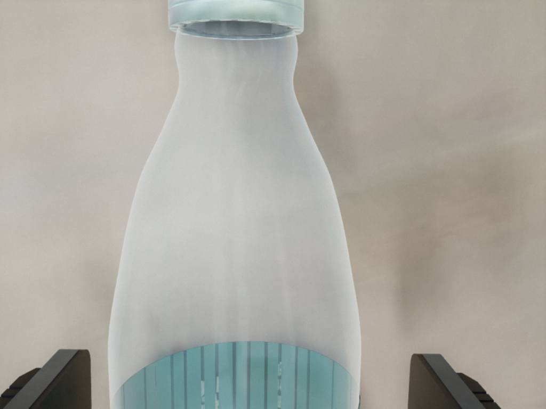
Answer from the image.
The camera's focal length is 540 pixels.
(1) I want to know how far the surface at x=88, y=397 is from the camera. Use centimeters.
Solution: 14.2 cm.
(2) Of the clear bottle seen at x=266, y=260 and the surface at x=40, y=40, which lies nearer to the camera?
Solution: The clear bottle seen at x=266, y=260.
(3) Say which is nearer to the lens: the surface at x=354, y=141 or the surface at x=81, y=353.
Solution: The surface at x=81, y=353.
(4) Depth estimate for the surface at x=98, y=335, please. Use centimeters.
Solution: 17.3 cm.
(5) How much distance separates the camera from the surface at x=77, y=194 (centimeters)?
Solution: 16.5 cm.
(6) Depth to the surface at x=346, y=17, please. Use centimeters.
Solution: 15.7 cm.
